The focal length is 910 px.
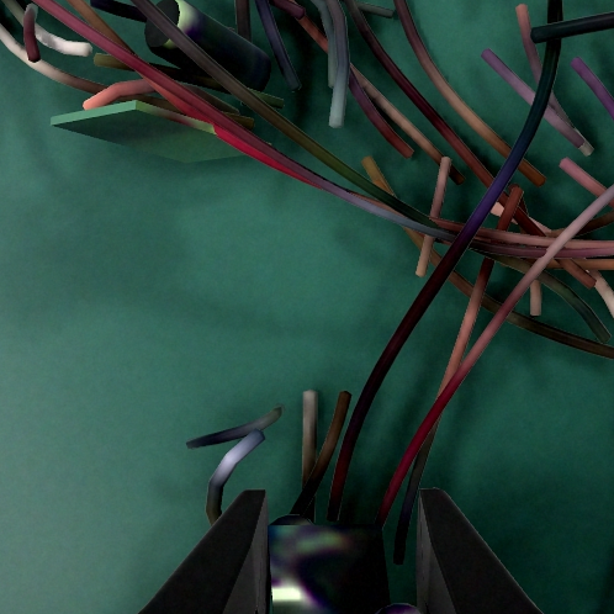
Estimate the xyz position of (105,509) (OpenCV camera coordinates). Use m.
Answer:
(-0.028, 0.029, 0.129)

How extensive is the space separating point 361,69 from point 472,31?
0.02 m

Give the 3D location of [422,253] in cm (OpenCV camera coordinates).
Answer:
(1.5, -0.7, 11.6)

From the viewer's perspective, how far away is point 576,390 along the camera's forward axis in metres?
0.12

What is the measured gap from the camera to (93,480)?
12.8 cm

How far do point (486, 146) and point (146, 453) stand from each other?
0.208 ft

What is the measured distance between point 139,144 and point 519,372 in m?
0.06

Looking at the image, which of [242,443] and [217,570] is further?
[242,443]

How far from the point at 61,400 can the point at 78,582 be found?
26 millimetres

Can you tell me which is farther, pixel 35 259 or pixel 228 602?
pixel 35 259

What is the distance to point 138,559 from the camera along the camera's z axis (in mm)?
129

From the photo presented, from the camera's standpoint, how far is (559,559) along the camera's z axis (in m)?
0.13

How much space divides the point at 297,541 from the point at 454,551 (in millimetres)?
27

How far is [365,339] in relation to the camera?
0.411 feet

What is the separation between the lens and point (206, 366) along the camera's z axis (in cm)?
12.6

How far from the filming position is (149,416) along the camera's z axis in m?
0.13

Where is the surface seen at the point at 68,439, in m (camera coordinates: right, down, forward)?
(-0.033, 0.019, 0.128)

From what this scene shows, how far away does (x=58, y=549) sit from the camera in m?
0.13

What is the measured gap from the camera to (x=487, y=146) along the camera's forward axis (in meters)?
0.12

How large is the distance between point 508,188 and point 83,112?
0.05 metres

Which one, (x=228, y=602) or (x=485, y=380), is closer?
(x=228, y=602)
